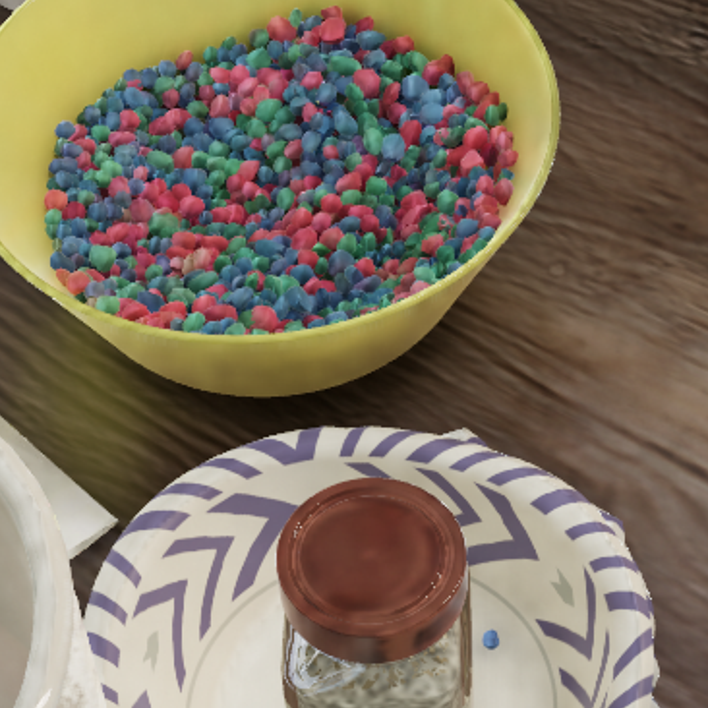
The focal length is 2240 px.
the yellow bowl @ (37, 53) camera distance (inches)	27.1
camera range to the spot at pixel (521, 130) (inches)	26.2
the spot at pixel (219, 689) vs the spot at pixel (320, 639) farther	spot at pixel (219, 689)
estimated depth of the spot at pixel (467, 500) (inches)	24.0
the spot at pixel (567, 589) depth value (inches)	23.4
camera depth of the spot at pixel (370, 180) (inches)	26.9
